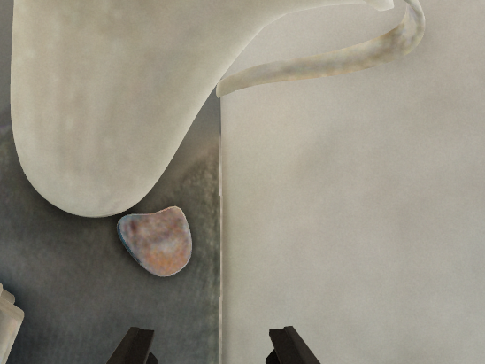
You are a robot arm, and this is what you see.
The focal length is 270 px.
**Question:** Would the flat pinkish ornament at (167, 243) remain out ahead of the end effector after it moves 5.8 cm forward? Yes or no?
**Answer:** yes

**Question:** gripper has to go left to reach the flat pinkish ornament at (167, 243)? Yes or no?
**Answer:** yes

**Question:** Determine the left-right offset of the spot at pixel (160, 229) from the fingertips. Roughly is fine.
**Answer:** 4 cm left, roughly.

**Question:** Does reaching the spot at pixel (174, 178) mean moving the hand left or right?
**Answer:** The spot at pixel (174, 178)? left.

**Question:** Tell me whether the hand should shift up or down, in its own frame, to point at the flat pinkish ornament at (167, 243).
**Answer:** Move the gripper up.

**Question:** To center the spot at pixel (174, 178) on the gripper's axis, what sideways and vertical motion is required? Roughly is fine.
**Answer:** Move 3 cm left and 8 cm up.

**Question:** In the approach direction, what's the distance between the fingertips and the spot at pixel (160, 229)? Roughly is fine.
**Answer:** 9 cm from the fingertips.

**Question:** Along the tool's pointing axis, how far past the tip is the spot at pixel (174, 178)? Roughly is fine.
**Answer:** The spot at pixel (174, 178): 11 cm.

